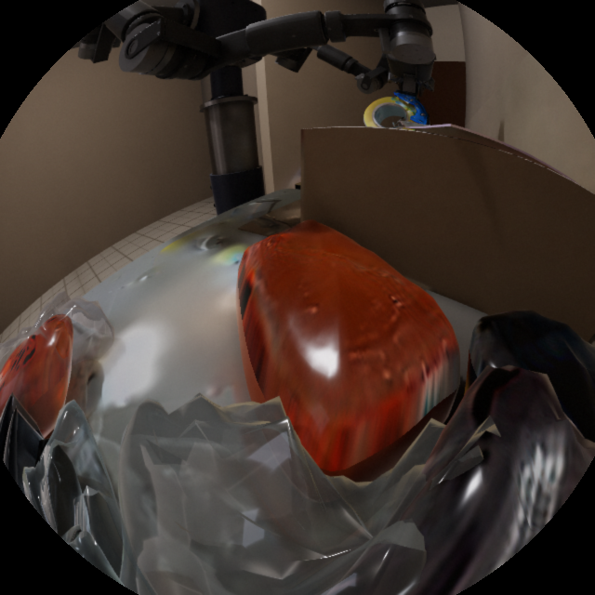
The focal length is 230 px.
How far off is the spot at <494, 200> from whoever took this picture? Measure in meters. Reply in plain English. The camera sees the spot at <494, 200> at a depth of 0.129m.
Find the distance between the spot at <455, 337> and the camera. Measure in meters. Reply in plain English. The spot at <455, 337> sits 0.113m from the camera.
From this vantage point, how far off is the spot at <527, 174>? Measure in meters. Reply in plain English. From the lens, the spot at <527, 174> is about 0.096m away.
What margin of depth does the spot at <238, 82> have over the spot at <483, 196>? Measure in meters. Reply in plain English. With the spot at <483, 196> set to zero depth, the spot at <238, 82> sits at 0.330m.
